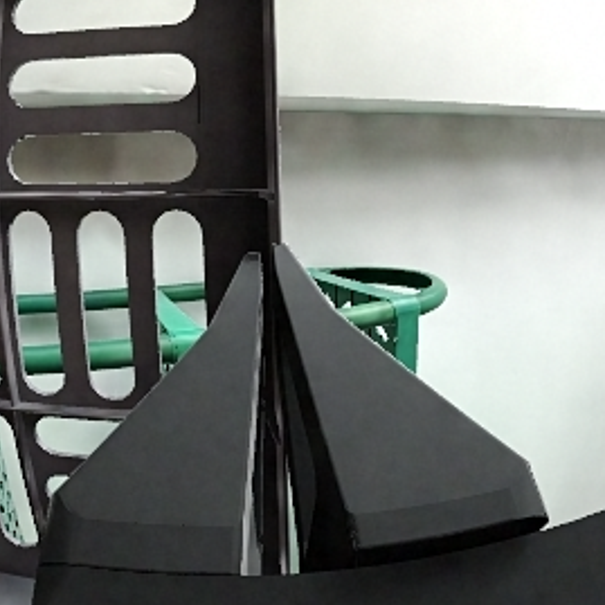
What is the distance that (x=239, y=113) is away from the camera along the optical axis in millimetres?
119

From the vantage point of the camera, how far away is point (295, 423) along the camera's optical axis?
10.0 centimetres

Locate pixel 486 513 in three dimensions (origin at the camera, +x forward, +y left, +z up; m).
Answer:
(0.044, -0.016, -0.020)

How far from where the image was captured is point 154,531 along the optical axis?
0.045m

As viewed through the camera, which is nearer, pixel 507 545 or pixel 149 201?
pixel 507 545

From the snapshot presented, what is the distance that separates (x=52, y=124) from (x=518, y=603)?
0.130 metres

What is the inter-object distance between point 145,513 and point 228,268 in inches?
3.37

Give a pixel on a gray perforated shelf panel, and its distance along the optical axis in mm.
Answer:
(223, 210), 124 mm

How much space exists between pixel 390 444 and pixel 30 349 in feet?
1.091

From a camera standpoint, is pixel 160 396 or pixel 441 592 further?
pixel 160 396

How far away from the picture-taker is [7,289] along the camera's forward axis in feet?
0.406

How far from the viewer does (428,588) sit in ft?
0.142

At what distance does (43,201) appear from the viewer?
0.119m

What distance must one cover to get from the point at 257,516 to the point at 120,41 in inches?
4.32

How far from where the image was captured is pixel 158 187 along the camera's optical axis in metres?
0.121

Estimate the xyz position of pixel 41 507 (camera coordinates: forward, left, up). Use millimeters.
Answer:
(141, 75, -67)

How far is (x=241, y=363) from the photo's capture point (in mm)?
72
